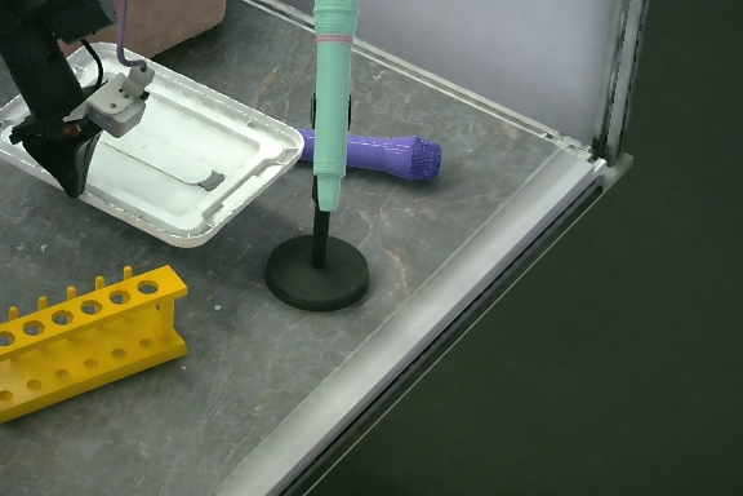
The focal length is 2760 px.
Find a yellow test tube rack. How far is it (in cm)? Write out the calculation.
Pixel: (44, 382)
Endpoints: (68, 287), (104, 384)
Apparent size = sqrt((104 - 68)^2 + (384 - 287)^2) = 103 px
Physical size ≈ 10.5 cm
Depth = focal length * physical size / apparent size = 2760 * 10.5 / 103 = 281.4 cm
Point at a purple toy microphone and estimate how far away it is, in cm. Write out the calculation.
Pixel: (366, 151)
Endpoints: (393, 138), (393, 174)
Apparent size = 174 - 138 = 36 px
Physical size ≈ 3.9 cm
Depth = focal length * physical size / apparent size = 2760 * 3.9 / 36 = 299.0 cm
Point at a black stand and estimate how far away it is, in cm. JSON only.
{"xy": [308, 286], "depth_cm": 288.9}
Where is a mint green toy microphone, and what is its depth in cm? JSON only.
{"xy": [329, 103], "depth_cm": 273.8}
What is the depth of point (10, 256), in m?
2.911
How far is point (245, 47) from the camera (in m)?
3.223
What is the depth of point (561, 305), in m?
4.073
